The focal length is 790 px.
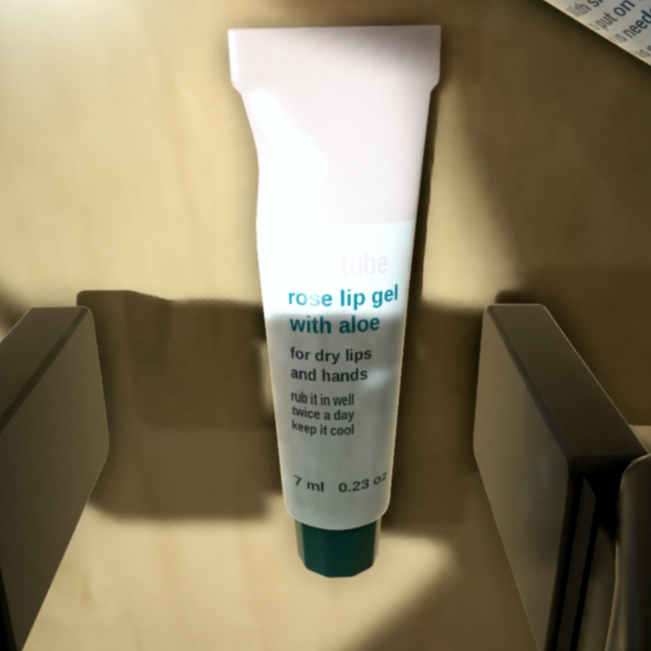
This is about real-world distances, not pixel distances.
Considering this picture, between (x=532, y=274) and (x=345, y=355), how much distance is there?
0.090 ft

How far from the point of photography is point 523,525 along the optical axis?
3.08 inches

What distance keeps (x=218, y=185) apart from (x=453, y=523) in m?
0.060

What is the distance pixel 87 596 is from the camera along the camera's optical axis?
0.124m

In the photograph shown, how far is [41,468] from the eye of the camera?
7.8 centimetres

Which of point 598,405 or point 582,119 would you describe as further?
point 582,119

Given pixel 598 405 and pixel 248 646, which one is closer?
pixel 598 405

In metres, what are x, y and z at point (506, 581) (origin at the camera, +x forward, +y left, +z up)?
(0.121, -0.028, -0.039)

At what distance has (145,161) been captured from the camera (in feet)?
0.321

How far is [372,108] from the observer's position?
0.089 metres

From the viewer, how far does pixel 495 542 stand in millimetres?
119

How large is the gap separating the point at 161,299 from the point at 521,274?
0.047 metres

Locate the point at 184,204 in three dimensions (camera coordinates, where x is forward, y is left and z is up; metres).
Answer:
(0.100, 0.018, 0.015)

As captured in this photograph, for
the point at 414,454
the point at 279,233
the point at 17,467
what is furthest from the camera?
the point at 414,454

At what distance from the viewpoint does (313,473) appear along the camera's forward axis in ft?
0.324

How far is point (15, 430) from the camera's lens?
7.2cm

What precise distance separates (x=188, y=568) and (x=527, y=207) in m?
0.073

